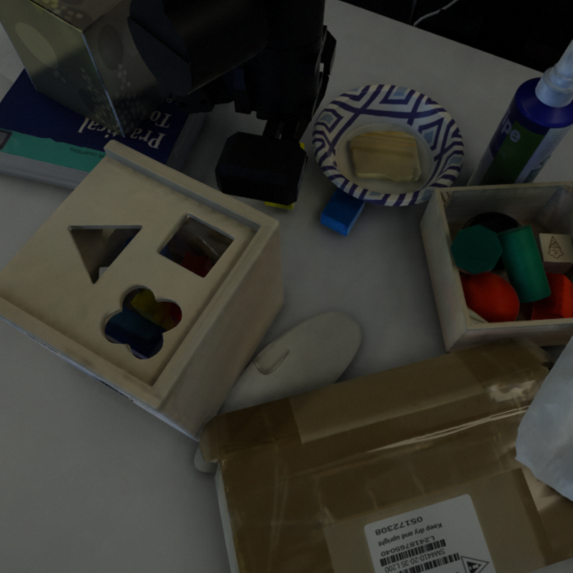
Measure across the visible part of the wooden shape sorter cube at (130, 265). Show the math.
Actual size ~ 18.0 cm
Edge pixels: (50, 216), (258, 344)
Apparent size = sqrt((258 - 50)**2 + (344 - 216)**2) = 244 px
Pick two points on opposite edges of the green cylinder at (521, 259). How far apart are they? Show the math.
Actual size ~ 6.2 cm
Edge pixels: (512, 228), (534, 300)
Apparent size = sqrt((534 - 512)**2 + (300 - 228)**2) = 75 px
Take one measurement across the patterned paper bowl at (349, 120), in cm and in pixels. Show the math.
Actual size ~ 14.9 cm
Edge pixels: (312, 145), (463, 145)
Apparent size = 463 - 312 = 151 px
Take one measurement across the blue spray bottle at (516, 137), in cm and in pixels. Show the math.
Actual size ~ 5.0 cm
Edge pixels: (497, 127), (551, 155)
Apparent size = sqrt((551 - 497)**2 + (155 - 127)**2) = 61 px
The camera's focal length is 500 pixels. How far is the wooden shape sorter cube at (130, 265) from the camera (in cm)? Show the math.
Depth = focal length * actual size / apparent size = 500 * 18.0 / 244 = 36.9 cm
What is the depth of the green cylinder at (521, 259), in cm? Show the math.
Depth = focal length * actual size / apparent size = 500 * 6.2 / 75 = 41.3 cm
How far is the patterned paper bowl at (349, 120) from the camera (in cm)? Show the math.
Depth = focal length * actual size / apparent size = 500 * 14.9 / 151 = 49.3 cm
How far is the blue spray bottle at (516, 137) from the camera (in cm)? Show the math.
Depth = focal length * actual size / apparent size = 500 * 5.0 / 61 = 41.0 cm
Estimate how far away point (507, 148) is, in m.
0.424
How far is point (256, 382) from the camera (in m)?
0.415
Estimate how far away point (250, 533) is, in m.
0.322
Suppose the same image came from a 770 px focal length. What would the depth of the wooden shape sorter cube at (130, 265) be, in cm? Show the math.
Depth = focal length * actual size / apparent size = 770 * 18.0 / 244 = 56.8 cm
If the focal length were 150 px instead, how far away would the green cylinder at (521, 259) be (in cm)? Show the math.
Depth = focal length * actual size / apparent size = 150 * 6.2 / 75 = 12.4 cm
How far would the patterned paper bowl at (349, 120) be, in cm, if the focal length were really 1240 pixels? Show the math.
Depth = focal length * actual size / apparent size = 1240 * 14.9 / 151 = 122.4 cm
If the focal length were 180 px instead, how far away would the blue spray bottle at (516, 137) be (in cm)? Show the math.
Depth = focal length * actual size / apparent size = 180 * 5.0 / 61 = 14.8 cm
